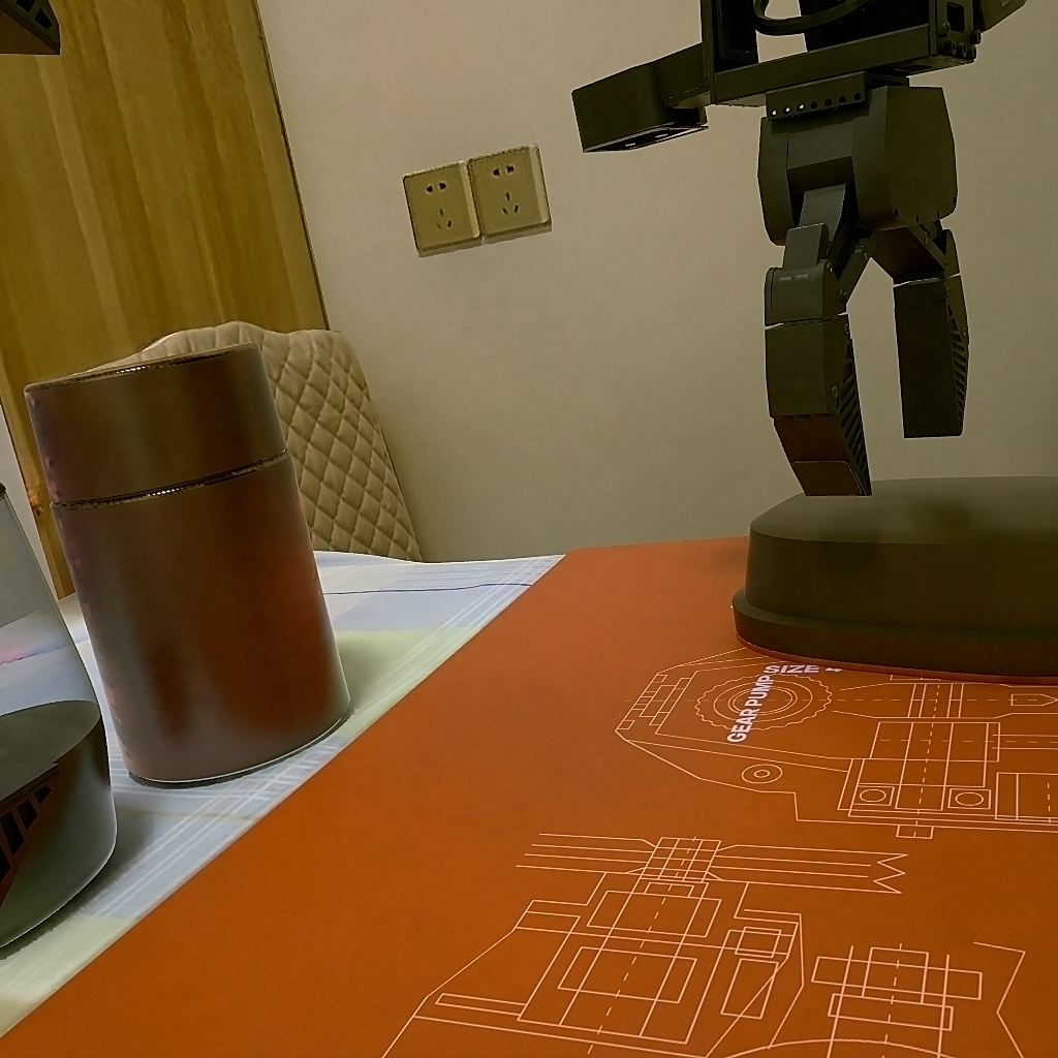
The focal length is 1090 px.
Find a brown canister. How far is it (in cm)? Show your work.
Position in the image: (210, 467)
Endpoints: (141, 361), (240, 771)
Span in pixels = √((240 − 141)² + (771 − 361)²) = 422 px
Real span ≈ 18.1 cm
Depth = focal length × real span / span in pixels = 1090 × 18.1 / 422 = 46.8 cm
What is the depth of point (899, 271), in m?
0.519
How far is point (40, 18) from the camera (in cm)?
15.9
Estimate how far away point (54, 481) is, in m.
0.466
